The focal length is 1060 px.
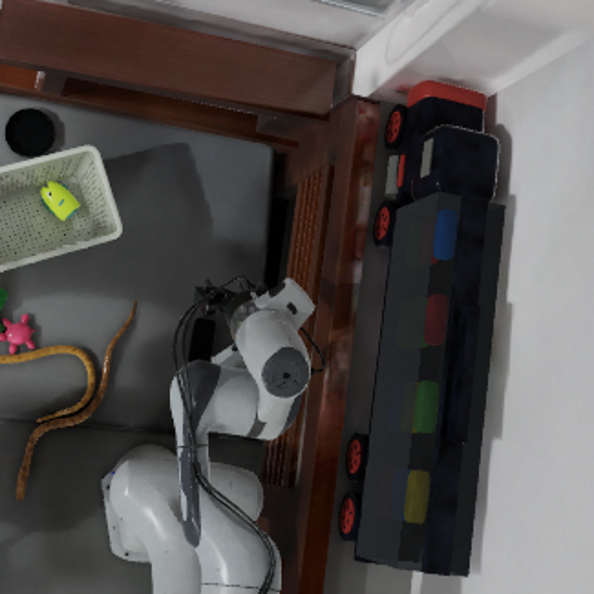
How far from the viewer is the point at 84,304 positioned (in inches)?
81.35

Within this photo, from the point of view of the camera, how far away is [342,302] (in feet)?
6.039

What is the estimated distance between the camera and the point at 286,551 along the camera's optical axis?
1856 millimetres

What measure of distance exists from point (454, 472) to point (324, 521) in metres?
0.265

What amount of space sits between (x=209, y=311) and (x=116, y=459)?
533 mm

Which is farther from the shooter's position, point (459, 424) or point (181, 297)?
point (181, 297)

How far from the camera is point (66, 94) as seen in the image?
2059 millimetres

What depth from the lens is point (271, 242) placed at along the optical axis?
7.570 feet

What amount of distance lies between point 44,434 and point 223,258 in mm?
499

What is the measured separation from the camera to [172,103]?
212.7 cm

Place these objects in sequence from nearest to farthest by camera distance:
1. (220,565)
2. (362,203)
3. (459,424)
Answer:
(220,565), (459,424), (362,203)

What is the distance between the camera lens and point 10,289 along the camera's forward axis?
2.022 meters

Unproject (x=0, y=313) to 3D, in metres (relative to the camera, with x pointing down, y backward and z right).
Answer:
(0.032, -2.012, -0.567)

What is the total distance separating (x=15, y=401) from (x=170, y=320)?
0.341 m

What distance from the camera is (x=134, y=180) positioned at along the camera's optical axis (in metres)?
2.124

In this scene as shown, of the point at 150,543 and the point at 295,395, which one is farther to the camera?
the point at 150,543

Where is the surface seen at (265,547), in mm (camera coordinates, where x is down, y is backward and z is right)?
(344, -1469, -43)
